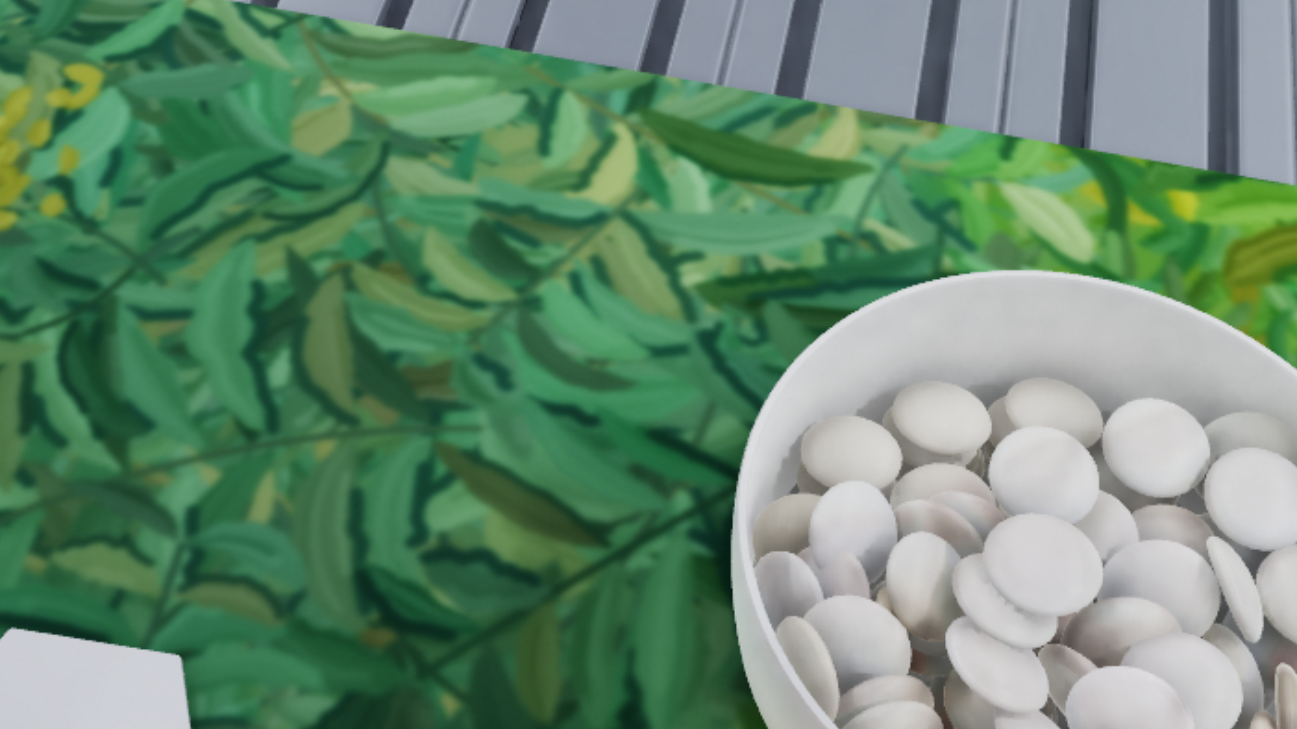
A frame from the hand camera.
The white stone at (1062,561): how wide? Use a full sentence.
Answer:
A grasp on the white stone at (1062,561) requires a jaw opening of about 2.1 centimetres.
How far is the white stone at (1062,561) from me, looking through this camera? Use a full sentence.
Answer:
The white stone at (1062,561) lies at roughly 23.6 centimetres from the camera.
